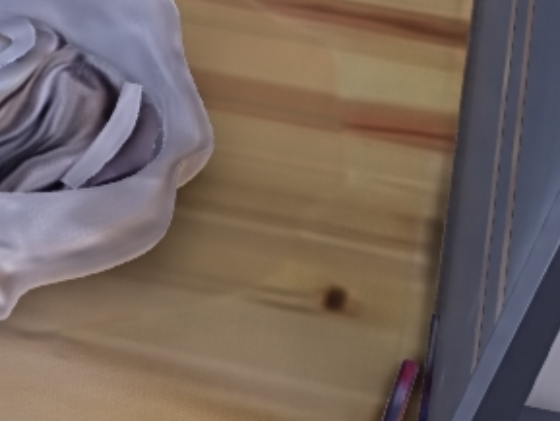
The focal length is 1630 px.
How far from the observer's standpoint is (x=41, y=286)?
1.212m

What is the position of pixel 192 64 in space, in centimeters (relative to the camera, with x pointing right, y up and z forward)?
(-7.1, 11.8, 132.3)

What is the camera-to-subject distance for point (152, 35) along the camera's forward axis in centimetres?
121.8

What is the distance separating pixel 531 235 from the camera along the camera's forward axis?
86.0 centimetres

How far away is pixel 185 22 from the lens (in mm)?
1343

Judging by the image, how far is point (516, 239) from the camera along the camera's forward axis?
0.912 meters

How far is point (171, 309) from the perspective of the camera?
121.2 centimetres

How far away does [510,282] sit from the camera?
35.60 inches

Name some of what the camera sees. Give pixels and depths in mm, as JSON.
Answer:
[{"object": "white bag", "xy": [111, 12], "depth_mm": 1218}]

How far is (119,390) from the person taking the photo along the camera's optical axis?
117.6 centimetres
